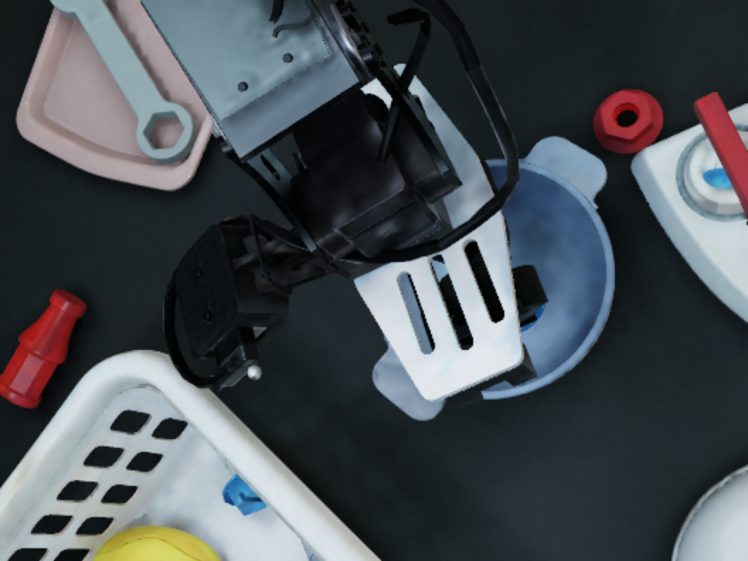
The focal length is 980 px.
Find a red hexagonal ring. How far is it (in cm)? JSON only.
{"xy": [605, 128], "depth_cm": 51.2}
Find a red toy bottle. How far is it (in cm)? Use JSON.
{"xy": [30, 361], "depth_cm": 62.0}
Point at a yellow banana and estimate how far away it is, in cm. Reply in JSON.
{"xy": [148, 544], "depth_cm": 56.2}
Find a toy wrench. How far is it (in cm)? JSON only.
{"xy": [138, 95], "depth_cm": 62.5}
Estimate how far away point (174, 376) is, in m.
0.480
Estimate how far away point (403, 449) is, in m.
0.547
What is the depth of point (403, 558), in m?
0.540
